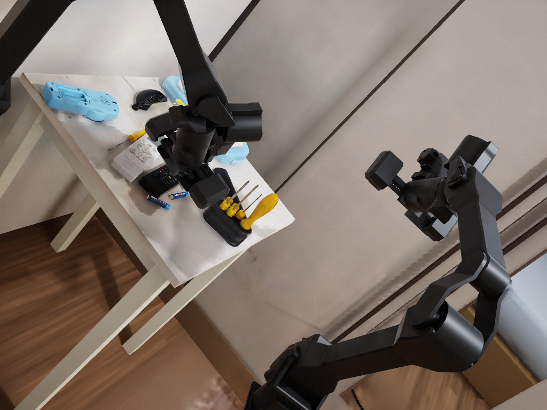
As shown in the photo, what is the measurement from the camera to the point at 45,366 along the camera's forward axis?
54.34 inches

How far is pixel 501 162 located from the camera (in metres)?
1.208

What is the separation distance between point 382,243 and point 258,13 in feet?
2.336

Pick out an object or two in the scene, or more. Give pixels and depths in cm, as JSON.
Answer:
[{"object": "large yellow screwdriver", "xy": [256, 213], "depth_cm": 99.8}, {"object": "blue toy phone", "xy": [71, 100], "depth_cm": 93.6}]

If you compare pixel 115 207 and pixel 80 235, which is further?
pixel 80 235

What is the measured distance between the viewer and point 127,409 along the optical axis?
1.459 m

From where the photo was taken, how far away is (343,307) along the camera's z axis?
149.9 cm

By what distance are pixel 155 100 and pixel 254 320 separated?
811mm

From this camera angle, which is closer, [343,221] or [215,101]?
[215,101]

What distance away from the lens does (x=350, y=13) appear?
1.279m

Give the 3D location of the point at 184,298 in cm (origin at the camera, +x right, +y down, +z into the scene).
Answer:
(-25.1, 26.3, 142.9)

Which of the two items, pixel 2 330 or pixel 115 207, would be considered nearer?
pixel 115 207

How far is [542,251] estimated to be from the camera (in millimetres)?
1216

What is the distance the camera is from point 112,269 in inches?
68.67

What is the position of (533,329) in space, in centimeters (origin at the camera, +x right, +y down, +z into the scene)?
(64.8, 31.0, 126.9)

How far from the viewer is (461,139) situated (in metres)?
1.236

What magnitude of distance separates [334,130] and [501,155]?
0.421 m

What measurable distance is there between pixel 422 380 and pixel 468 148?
2.859 ft
